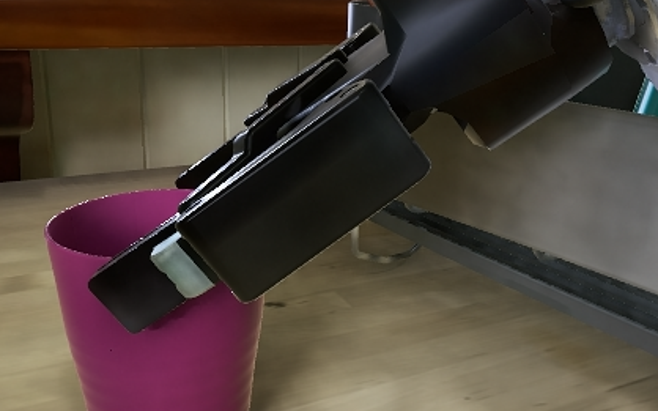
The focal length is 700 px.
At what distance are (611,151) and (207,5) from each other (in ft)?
1.061

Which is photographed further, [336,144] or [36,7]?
[36,7]

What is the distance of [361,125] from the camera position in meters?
0.161

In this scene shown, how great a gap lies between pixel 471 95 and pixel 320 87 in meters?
0.045

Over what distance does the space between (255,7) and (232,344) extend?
0.332 metres

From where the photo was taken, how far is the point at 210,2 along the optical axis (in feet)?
1.618

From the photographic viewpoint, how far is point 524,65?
7.40 inches

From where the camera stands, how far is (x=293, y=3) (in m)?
0.520

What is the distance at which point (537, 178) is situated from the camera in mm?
293

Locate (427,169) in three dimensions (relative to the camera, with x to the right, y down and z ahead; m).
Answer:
(0.024, -0.009, 0.166)

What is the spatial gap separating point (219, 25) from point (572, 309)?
320mm

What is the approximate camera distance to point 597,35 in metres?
0.186

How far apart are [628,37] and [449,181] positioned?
136 mm

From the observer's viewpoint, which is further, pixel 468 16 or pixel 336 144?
pixel 468 16

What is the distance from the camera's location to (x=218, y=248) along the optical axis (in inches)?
6.61

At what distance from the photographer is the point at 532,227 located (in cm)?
30.0

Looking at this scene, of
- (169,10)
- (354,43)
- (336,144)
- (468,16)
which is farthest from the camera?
(169,10)

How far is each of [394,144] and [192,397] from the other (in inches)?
4.81

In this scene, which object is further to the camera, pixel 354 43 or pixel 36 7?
pixel 36 7

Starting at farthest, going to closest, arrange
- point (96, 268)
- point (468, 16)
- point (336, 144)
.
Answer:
1. point (96, 268)
2. point (468, 16)
3. point (336, 144)

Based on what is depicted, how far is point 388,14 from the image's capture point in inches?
7.52

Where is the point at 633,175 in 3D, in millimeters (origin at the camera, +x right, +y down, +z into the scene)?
(114, -11, 258)

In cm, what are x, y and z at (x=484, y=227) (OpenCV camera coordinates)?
(7.2, 1.0, 32.2)
